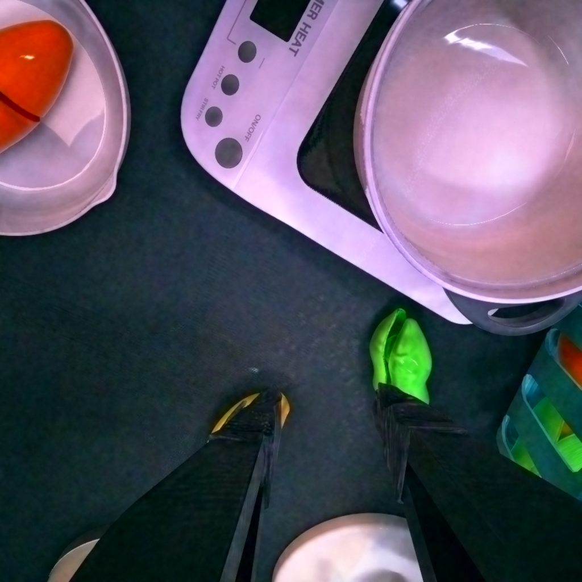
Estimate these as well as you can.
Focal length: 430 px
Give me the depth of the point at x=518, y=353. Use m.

0.269 m

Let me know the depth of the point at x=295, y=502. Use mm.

305 mm

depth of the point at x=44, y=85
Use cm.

18.1 cm

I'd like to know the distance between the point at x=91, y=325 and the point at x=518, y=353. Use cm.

25.9 cm

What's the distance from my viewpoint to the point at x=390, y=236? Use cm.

14.4 cm

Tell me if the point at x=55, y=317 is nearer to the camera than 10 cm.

no

